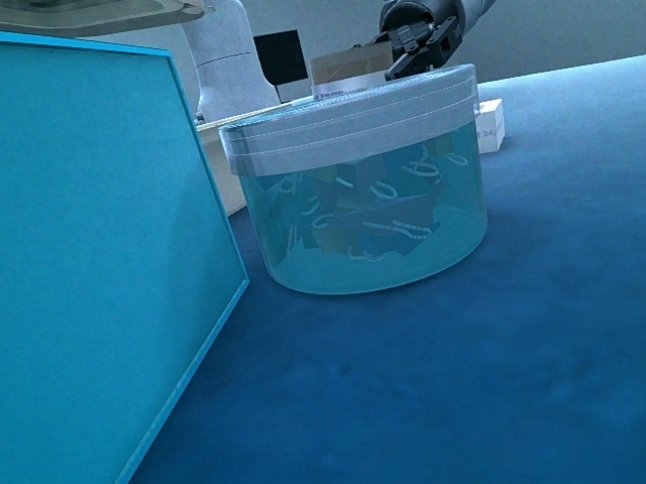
Give me the depth of the clear round jar at pixel column 441, row 193. Measure in centimetres.
Answer:
14.2 cm
How far is point column 248, row 52 from the clear round jar at pixel column 441, row 193 in centimetres?
Answer:
68.4 cm
How much distance separates the camera from point column 239, row 263 in centimetres?
Answer:
18.4 cm
Could you tell me how far apart point column 217, row 106 and point column 127, row 83 really are in centimetres?
Answer:
63.7 cm
camera to point column 248, row 52 distance pls
Measure in centimetres.
Answer:
73.2 cm
Work out how far point column 105, row 98 is from the camera's viewpoint. Measure in centimetres.
Answer:
12.0 cm
For this image, is the camera closer to point column 68, row 209 or not, when compared with point column 217, row 106? Return a boolean.
Answer:
True
